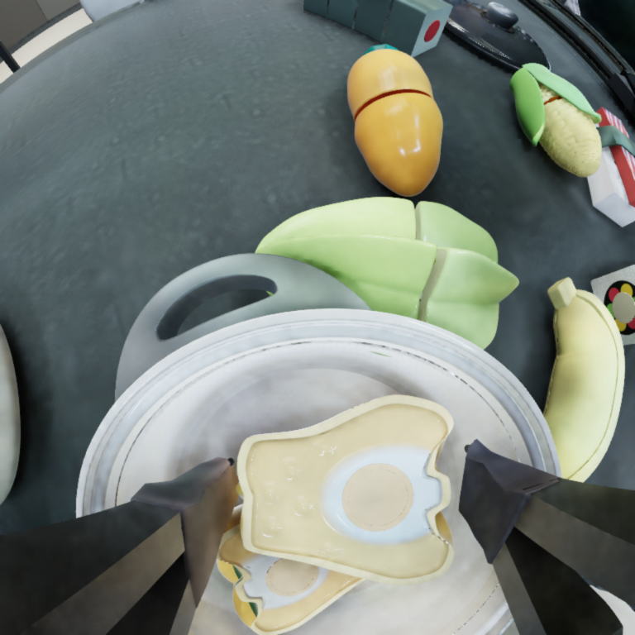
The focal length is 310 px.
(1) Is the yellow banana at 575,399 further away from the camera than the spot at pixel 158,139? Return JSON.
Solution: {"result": false}
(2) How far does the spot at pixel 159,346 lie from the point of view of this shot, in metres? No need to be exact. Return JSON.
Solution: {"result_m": 0.06}
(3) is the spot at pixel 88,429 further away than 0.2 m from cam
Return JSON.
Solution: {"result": false}
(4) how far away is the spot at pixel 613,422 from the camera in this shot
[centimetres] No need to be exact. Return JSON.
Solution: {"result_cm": 8}
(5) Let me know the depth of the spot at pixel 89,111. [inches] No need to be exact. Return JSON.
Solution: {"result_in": 5}
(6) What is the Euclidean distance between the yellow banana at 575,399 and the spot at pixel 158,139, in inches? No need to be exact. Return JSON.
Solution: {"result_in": 8}
